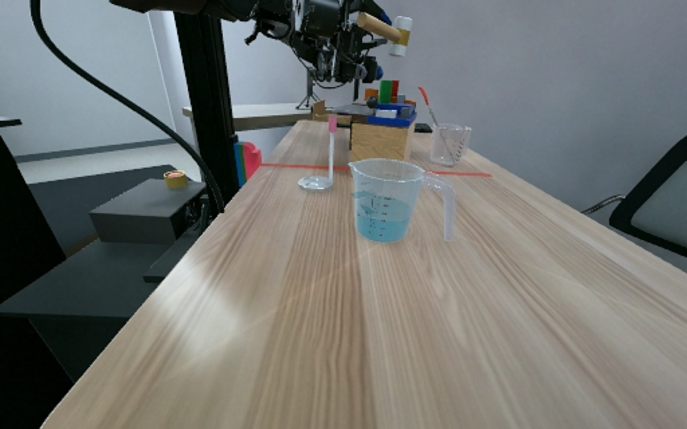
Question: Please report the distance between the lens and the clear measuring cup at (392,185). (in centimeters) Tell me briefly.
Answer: It's roughly 30.1 cm from the lens.

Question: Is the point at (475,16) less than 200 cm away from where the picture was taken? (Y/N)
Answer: Y

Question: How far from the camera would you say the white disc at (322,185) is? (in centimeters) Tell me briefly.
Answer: Looks like 49.5 cm.

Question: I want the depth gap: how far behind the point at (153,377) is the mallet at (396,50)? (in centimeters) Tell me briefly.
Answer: Estimated 31.3 cm.

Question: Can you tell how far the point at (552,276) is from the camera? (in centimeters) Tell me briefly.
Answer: 30.7 cm from the camera.

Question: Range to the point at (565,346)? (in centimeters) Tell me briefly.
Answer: It's 22.6 cm away.

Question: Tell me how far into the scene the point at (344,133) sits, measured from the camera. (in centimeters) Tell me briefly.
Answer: Somewhere near 97.9 cm.

